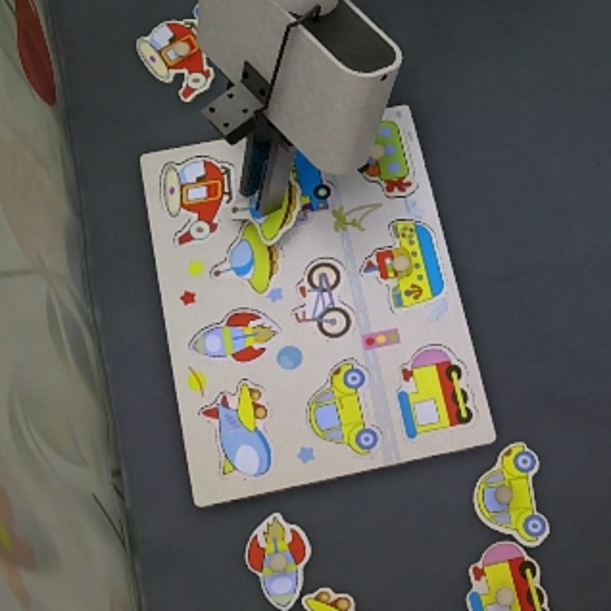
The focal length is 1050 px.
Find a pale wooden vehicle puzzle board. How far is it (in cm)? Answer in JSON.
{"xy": [277, 414], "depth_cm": 77.3}
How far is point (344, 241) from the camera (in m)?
0.823
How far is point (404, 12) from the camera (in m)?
0.911
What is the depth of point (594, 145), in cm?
87.0
